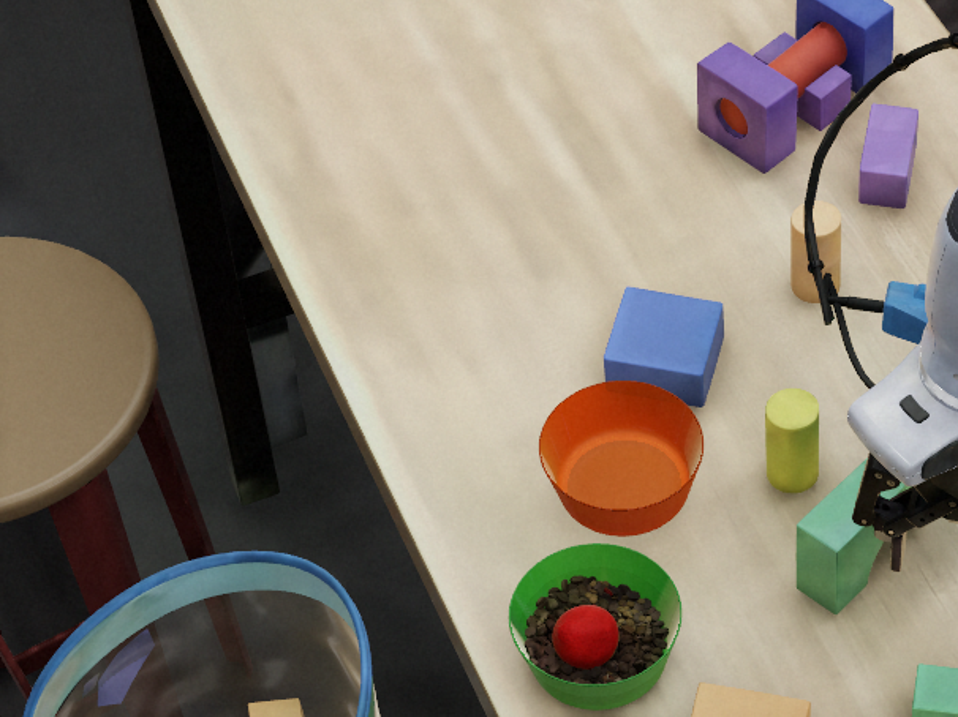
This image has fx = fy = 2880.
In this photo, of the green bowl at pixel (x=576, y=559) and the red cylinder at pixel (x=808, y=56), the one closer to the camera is the green bowl.
